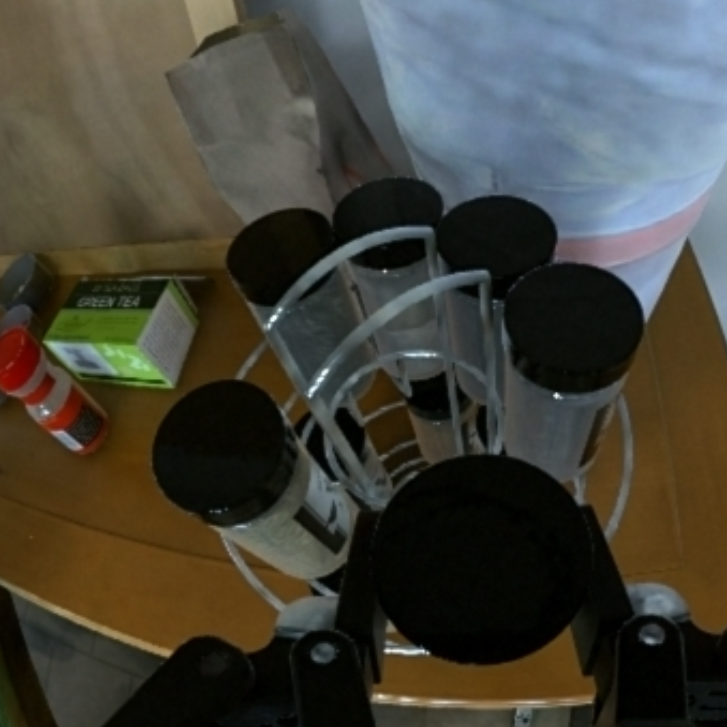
(1) farther from camera: the green box seen at (x=110, y=318) than the wire spice rack seen at (x=294, y=294)? True or false?
Solution: True.
(2) farther from camera: the spice jar seen at (x=294, y=507) than the point at (x=119, y=307)? True or false?
Solution: False.
(3) farther from camera: the point at (x=547, y=24) than the point at (x=350, y=633)? True or false?
Solution: True.
(4) farther from camera: the point at (x=603, y=116) than the point at (x=455, y=509)? True or false?
Solution: True.
(5) how far is the green box seen at (x=110, y=318) from the wire spice rack seen at (x=294, y=294) in real life
Use centimeters. Number only.
Solution: 37.4
(6) At what distance from the camera does the point at (x=417, y=562) appear (centimeters)? Number only.
Solution: 9.7
(7) From where this photo was taken, how far away is the point at (x=502, y=485) (centimeters)? Number only.
Solution: 10.0
